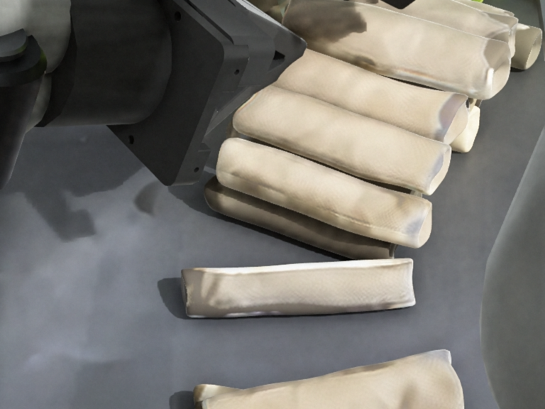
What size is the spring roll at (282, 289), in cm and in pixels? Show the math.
Actual span: about 9.8 cm
Edge pixels: (181, 294), (412, 283)
Apparent span = sqrt((412 - 181)^2 + (294 - 283)^2) = 231 px
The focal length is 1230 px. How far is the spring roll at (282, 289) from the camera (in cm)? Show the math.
Depth = focal length * actual span / apparent span = 1230 * 9.8 / 231 = 52.2 cm
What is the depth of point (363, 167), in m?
0.54
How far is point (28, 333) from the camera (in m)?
0.54
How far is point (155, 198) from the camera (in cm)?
58.5
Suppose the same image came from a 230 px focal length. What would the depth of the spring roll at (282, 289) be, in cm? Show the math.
Depth = focal length * actual span / apparent span = 230 * 9.8 / 231 = 9.8 cm
